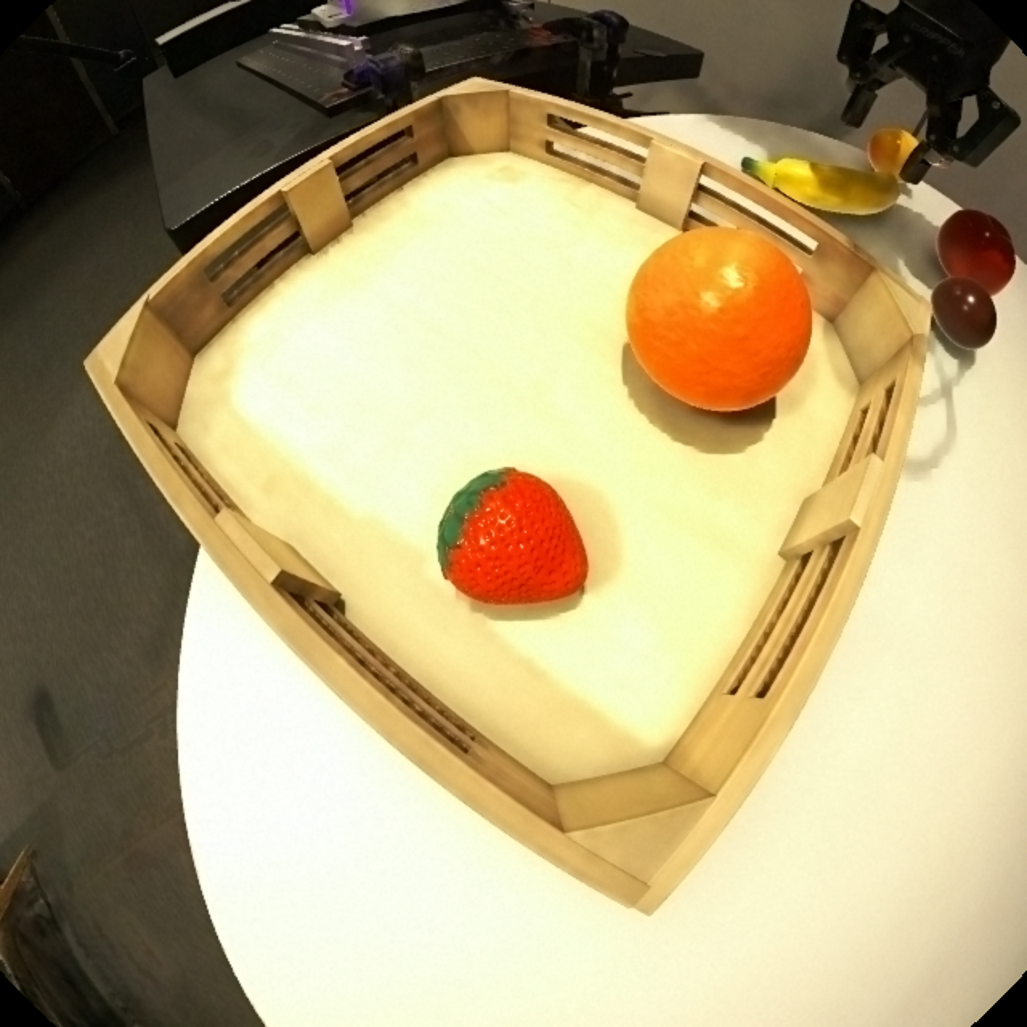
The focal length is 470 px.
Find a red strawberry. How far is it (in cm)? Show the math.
Location: (533, 552)
Edge pixels: (436, 550), (576, 525)
Apparent span = √((576 − 436)² + (550 − 525)²) = 142 px
Physical span ≈ 4.3 cm
Depth = focal length × physical span ÷ apparent span = 470 × 4.3 ÷ 142 = 14.2 cm
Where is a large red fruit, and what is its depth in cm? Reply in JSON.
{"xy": [962, 247], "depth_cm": 20.5}
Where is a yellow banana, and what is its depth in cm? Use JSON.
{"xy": [824, 185], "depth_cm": 22.2}
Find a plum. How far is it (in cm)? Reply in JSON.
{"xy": [968, 307], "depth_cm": 18.0}
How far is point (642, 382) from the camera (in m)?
0.190
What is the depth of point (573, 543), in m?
0.140
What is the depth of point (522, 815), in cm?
9.8
